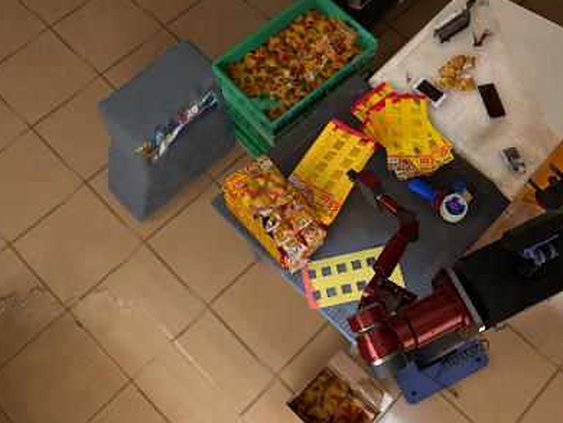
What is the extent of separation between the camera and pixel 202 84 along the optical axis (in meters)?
2.633

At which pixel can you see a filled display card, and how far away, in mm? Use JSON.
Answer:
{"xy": [272, 211], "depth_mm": 1917}

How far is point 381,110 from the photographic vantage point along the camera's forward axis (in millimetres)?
2282

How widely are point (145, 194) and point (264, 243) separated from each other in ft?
3.160

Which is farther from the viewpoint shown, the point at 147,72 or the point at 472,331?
the point at 147,72

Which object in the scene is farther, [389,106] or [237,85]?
[237,85]

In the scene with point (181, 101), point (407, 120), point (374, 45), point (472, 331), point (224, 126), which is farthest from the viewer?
point (224, 126)

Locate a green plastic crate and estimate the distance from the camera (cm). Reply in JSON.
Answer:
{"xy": [234, 96], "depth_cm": 248.4}

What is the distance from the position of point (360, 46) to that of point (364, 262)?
102.6 cm

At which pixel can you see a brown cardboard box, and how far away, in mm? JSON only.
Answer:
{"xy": [332, 409], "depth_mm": 2467}

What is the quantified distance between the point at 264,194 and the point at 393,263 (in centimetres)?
47.7

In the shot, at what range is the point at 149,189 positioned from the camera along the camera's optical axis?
2.781m

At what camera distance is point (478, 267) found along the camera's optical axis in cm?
144.4

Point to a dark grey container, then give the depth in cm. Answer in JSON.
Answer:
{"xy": [149, 137], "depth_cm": 257.0}

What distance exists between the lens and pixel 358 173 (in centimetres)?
193.6

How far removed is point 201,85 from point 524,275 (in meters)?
1.703

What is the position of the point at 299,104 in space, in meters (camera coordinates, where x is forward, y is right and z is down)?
(2.342, 0.073, -0.428)

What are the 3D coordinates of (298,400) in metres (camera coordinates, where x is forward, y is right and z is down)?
(2.491, 0.071, 0.793)

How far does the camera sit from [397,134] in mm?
2239

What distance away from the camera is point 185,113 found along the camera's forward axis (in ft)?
8.633

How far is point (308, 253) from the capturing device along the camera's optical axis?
201.7 centimetres
